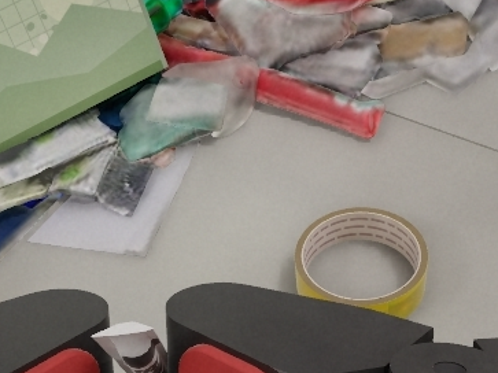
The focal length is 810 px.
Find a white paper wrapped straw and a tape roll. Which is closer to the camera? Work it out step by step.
White paper wrapped straw: pixel (122, 344), depth ≈ 16.4 cm
Tape roll: pixel (312, 237), depth ≈ 56.2 cm
Comparison: 16.4 < 56.2
Closer: white paper wrapped straw
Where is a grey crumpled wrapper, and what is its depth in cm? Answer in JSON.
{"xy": [361, 61], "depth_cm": 67.1}
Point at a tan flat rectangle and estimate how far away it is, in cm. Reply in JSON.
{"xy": [402, 43], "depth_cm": 69.1}
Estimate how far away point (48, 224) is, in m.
0.651
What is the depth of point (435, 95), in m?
0.665
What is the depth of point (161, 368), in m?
0.186
